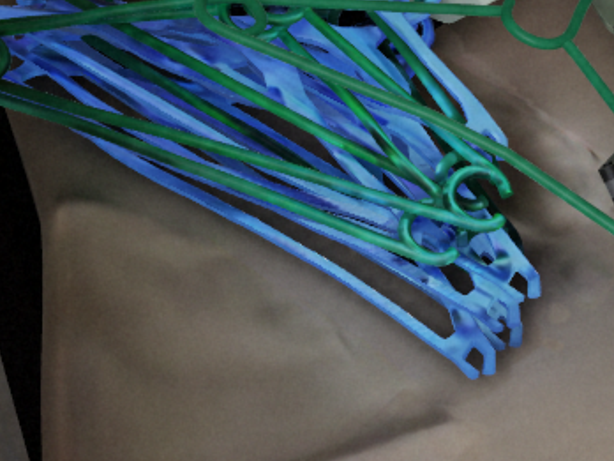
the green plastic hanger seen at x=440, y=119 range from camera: 71.5 centimeters
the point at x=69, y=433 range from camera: 73.5 centimeters
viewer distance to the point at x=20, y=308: 88.9 centimeters
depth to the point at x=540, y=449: 70.9 centimeters
